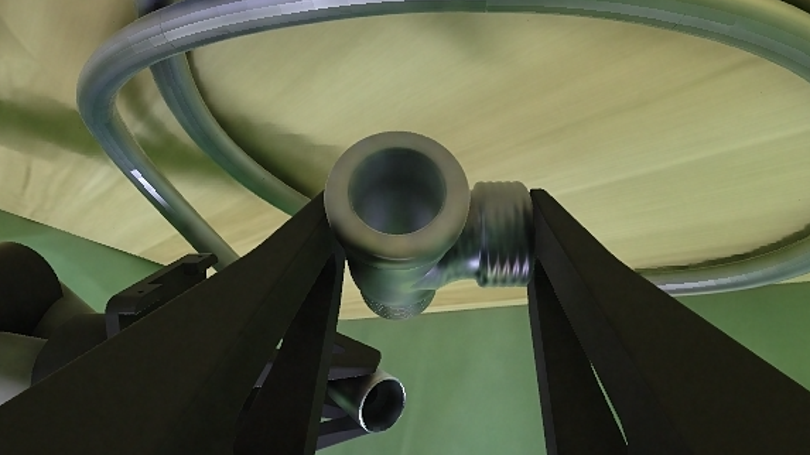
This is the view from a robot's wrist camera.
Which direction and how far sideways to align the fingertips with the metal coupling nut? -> 23 mm left
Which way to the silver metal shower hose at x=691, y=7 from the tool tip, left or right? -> Right
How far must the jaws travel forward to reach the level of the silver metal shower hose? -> About 46 mm
